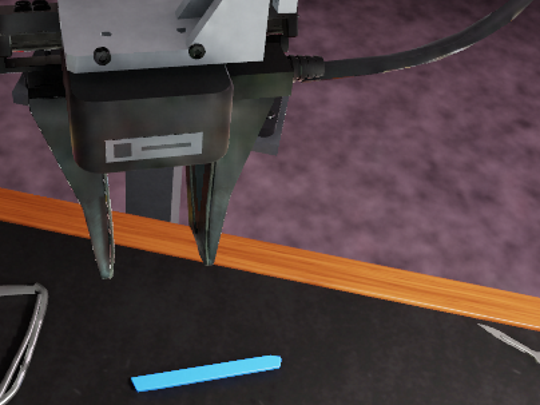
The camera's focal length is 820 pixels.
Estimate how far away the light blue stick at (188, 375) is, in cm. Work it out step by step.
True span ≈ 9.2 cm
Edge pixels: (133, 385), (280, 361)
Span in the image = √((280 - 133)² + (385 - 361)²) = 149 px
Distance = focal length · true span / span in the image = 820 · 9.2 / 149 = 50.6 cm
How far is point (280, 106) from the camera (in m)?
0.642
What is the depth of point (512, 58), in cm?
204.3
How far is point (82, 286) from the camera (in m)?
0.540
